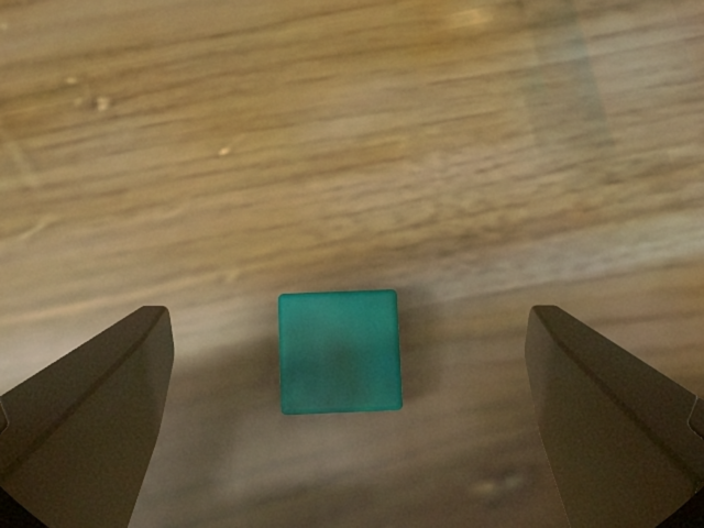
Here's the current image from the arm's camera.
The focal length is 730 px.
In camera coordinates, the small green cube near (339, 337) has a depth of 152 millimetres.
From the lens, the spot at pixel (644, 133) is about 186 millimetres away.
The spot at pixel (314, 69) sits 189 millimetres from the camera.
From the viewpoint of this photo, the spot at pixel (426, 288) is 179 millimetres away.
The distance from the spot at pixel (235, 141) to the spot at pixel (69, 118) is 43 millimetres.
